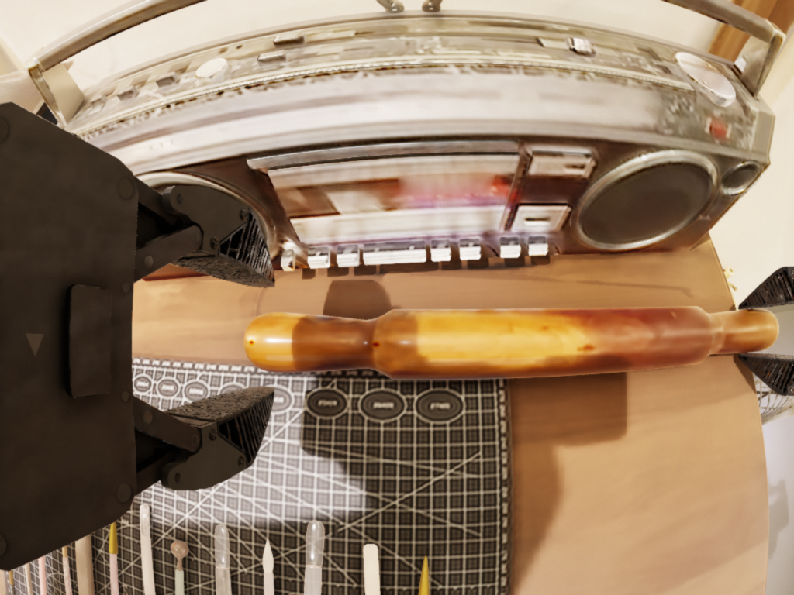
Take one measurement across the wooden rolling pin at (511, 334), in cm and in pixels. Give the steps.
Real size ≈ 4.0 cm
Opposite edges: (511, 309), (511, 377)
Apparent size = 377 - 309 = 68 px
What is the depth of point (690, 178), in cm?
17.9
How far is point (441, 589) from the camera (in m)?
0.183
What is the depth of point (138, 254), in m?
0.089
